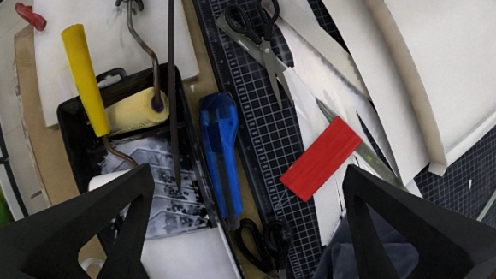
- in-plane offset from the gripper's centerline to the shallow white box located at (451, 8): 11.5 inches right, then 3.2 inches up
- nearer jaws the thin dark rod located at (172, 87) vs the yellow-handled paint roller located at (87, 97): the thin dark rod
- the black cutting mat located at (259, 134) depth along approach from the jaw tips: 6.2 inches
- side shift to align with the black cutting mat located at (259, 134): 0.5 inches right
- gripper proximity winner the surface at (138, 47) vs the yellow foam roller located at (122, 120): the yellow foam roller located at (122, 120)
- alignment offset from the tool axis to the surface at (458, 58): 11.7 inches right, then 0.6 inches up
